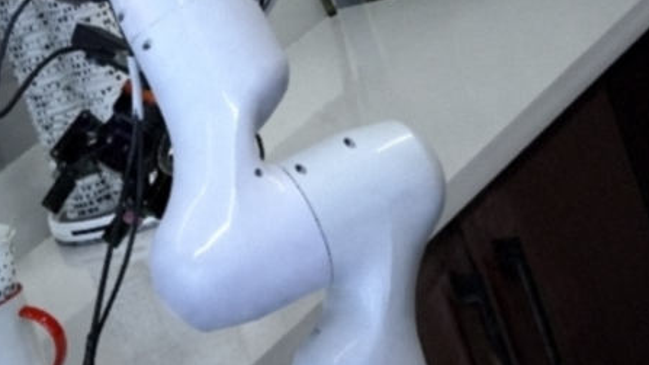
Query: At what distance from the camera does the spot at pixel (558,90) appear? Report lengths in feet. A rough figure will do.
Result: roughly 13 feet
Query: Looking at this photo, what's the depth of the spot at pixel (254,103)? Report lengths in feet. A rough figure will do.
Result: roughly 9 feet
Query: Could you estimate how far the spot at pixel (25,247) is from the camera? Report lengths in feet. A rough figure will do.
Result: roughly 13 feet
